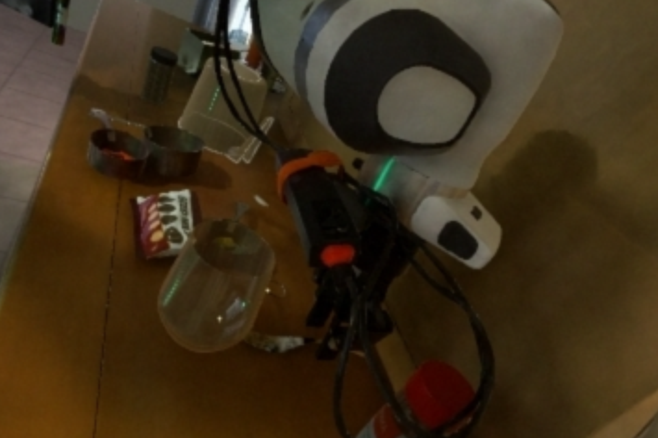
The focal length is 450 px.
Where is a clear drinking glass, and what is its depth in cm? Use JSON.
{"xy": [232, 292], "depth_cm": 36.8}
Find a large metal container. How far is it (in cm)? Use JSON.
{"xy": [180, 156], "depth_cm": 60.9}
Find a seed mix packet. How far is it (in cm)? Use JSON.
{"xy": [165, 229], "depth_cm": 49.7}
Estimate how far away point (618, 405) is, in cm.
32.1
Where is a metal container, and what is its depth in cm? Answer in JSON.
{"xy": [115, 140], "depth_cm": 61.0}
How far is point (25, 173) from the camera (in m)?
1.807
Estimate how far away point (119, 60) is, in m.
0.863
